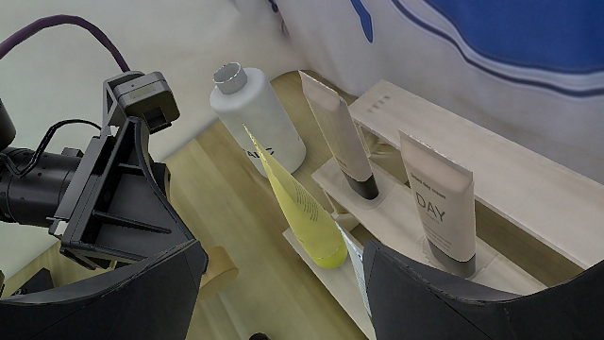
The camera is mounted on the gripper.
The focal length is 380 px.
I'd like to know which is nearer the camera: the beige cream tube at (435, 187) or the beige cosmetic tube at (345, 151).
beige cream tube

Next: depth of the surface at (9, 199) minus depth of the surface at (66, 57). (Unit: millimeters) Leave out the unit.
-202

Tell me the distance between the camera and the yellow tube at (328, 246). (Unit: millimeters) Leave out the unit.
308

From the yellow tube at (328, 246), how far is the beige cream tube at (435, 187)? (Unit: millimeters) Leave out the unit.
141

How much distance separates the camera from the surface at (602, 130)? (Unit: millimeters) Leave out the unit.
252

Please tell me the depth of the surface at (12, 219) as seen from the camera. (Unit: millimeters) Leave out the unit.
288

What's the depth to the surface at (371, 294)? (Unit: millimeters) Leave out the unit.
127

